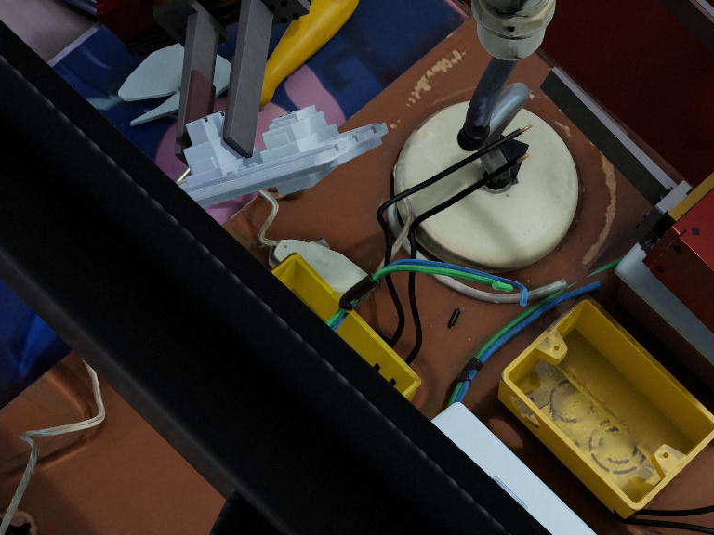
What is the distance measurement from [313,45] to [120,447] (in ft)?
0.94

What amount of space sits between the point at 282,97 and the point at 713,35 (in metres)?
0.28

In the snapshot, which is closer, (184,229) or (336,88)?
(184,229)

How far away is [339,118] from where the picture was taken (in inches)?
47.32

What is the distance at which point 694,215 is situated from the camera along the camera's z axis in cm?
100.5

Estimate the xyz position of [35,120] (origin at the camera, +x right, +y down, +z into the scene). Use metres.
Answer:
(-0.111, -0.051, 0.652)

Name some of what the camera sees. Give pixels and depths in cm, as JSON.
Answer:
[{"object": "black wire", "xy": [498, 172], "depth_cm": 103.3}, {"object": "long black wires", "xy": [668, 514], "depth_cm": 107.7}, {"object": "yellow wall box", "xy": [575, 385], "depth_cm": 112.2}, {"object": "white electrical plate", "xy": [225, 172], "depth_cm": 97.8}]

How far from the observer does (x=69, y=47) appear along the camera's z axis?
1207 millimetres

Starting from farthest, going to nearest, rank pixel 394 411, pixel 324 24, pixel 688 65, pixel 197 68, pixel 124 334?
pixel 688 65, pixel 324 24, pixel 197 68, pixel 124 334, pixel 394 411

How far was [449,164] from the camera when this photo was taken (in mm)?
1156

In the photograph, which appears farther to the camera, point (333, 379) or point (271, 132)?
point (271, 132)

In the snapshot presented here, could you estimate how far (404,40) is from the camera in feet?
4.02

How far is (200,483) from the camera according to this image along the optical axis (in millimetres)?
1096

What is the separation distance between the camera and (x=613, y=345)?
1.11 metres

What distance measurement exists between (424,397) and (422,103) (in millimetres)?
194

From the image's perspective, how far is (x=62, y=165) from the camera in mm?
696

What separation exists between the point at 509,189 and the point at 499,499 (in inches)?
24.67

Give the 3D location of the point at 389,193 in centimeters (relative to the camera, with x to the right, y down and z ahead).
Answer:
(2.0, -4.5, 116.8)
